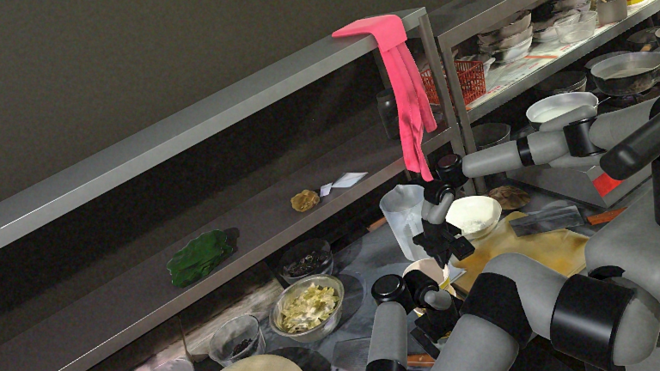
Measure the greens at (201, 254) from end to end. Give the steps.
Actual size ~ 19.3 cm
Endpoints: (171, 280), (225, 235)
Apparent size = sqrt((225 - 171)**2 + (280 - 235)**2) = 70 px
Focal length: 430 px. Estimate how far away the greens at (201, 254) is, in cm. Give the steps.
Distance = focal length * actual size / apparent size = 430 * 19.3 / 70 = 118.6 cm
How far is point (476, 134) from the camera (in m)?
1.816
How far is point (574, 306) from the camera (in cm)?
47.4
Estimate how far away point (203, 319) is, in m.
1.429
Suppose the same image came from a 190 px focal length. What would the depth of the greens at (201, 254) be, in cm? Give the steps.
Distance = focal length * actual size / apparent size = 190 * 19.3 / 70 = 52.4 cm
